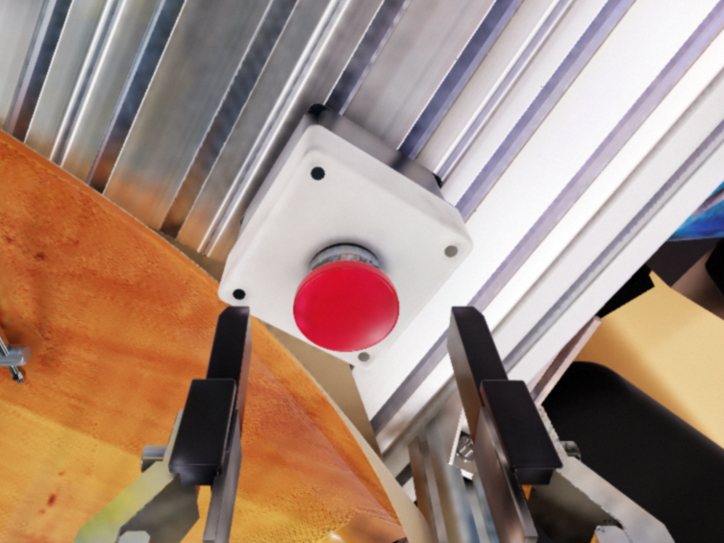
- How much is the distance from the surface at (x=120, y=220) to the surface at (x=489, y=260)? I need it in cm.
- It comes to 18.3 cm.
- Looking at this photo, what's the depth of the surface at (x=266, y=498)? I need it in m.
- Somewhere near 0.368 m.
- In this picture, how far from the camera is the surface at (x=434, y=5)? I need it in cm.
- 22.3 cm from the camera.
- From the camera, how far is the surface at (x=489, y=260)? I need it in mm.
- About 287 mm from the camera.
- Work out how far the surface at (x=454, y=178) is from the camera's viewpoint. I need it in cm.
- About 26.2 cm from the camera.
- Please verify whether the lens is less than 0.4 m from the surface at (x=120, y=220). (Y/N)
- Y
